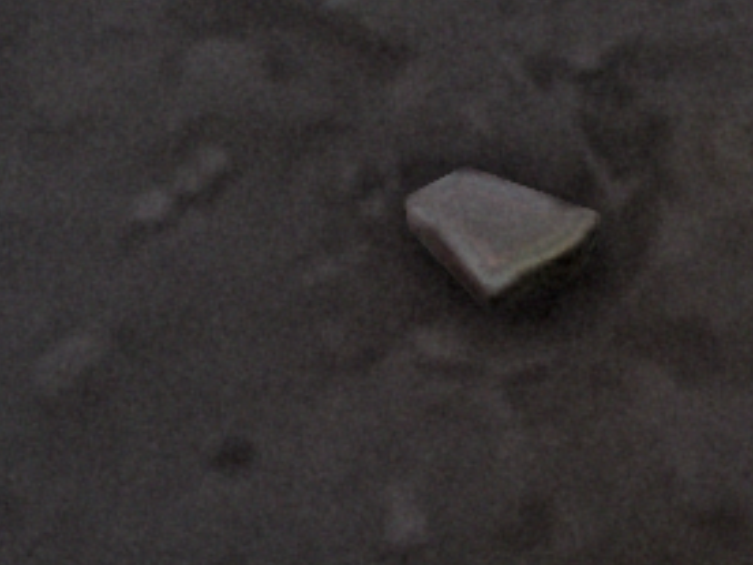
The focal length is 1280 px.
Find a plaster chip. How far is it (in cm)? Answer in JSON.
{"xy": [547, 255], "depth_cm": 20.4}
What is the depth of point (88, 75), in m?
0.238
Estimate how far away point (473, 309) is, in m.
0.210
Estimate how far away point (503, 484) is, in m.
0.193
